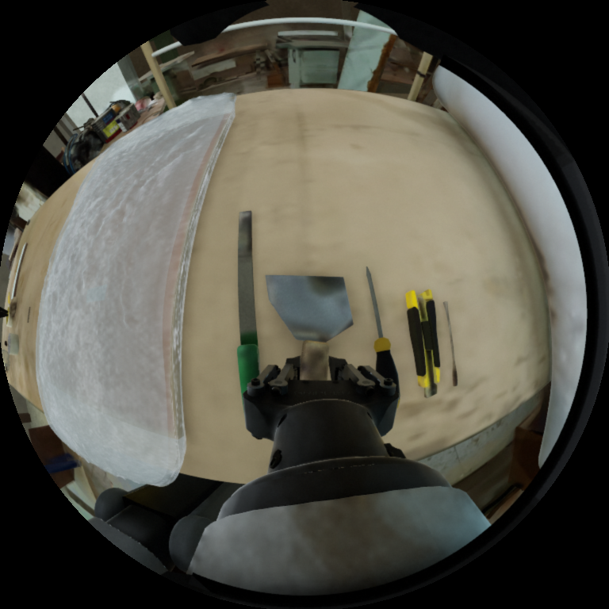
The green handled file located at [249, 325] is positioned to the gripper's left.
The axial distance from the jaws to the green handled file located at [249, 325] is 22 mm.
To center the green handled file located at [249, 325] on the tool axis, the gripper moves 77 mm to the left and 32 mm up.
